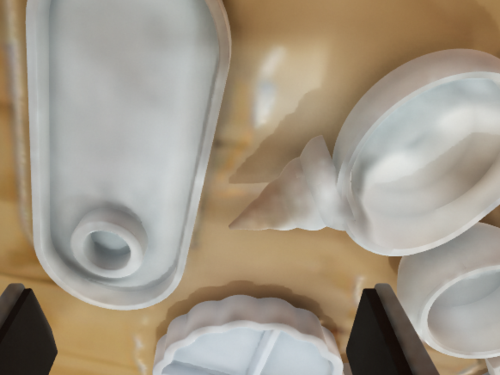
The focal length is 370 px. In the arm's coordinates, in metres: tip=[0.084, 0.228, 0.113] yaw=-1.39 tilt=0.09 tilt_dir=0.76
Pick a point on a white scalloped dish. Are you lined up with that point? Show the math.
White scalloped dish: at (298, 371)
Spot straight below the gripper: (218, 201)
Gap right in the image ≈ 0.045 m
Gap up in the image ≈ -0.101 m
Image right, in the arm's axes = (cos(yaw), sin(yaw)) = (cos(-1.39), sin(-1.39)) = (0.180, -0.984)
Image up, in the arm's axes = (-sin(yaw), cos(yaw)) = (0.984, 0.180)
Move = gap right × image right + gap up × image up = 0.045 × (0.180, -0.984) + (-0.101) × (0.984, 0.180) = (-0.091, -0.062) m
New position = tip + move = (0.084, 0.228) + (-0.091, -0.062) = (-0.007, 0.166) m
Length of the move = √((-0.091)² + (-0.062)²) = 0.110 m
Lined up (within 0.02 m)? 0.110 ≥ 0.02, so no
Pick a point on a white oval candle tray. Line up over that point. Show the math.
White oval candle tray: at (161, 72)
Spot straight below the gripper: (218, 201)
Gap right in the image ≈ -0.019 m
Gap up in the image ≈ 0.056 m
Image right, in the arm's axes = (cos(yaw), sin(yaw)) = (cos(-1.39), sin(-1.39)) = (0.180, -0.984)
Image up, in the arm's axes = (-sin(yaw), cos(yaw)) = (0.984, 0.180)
Move = gap right × image right + gap up × image up = -0.019 × (0.180, -0.984) + 0.056 × (0.984, 0.180) = (0.052, 0.029) m
New position = tip + move = (0.084, 0.228) + (0.052, 0.029) = (0.136, 0.257) m
Length of the move = √(0.052² + 0.029²) = 0.060 m
Lined up before the move (within 0.02 m)? 0.060 ≥ 0.02, so no
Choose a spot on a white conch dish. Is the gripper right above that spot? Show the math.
White conch dish: at (394, 156)
Spot straight below the gripper: (218, 201)
Gap right in the image ≈ 0.071 m
Gap up in the image ≈ 0.026 m
Image right, in the arm's axes = (cos(yaw), sin(yaw)) = (cos(-1.39), sin(-1.39)) = (0.180, -0.984)
Image up, in the arm's axes = (-sin(yaw), cos(yaw)) = (0.984, 0.180)
Move = gap right × image right + gap up × image up = 0.071 × (0.180, -0.984) + 0.026 × (0.984, 0.180) = (0.038, -0.065) m
New position = tip + move = (0.084, 0.228) + (0.038, -0.065) = (0.122, 0.163) m
Length of the move = √(0.038² + (-0.065)²) = 0.075 m
Lined up (within 0.02 m)? 0.075 ≥ 0.02, so no
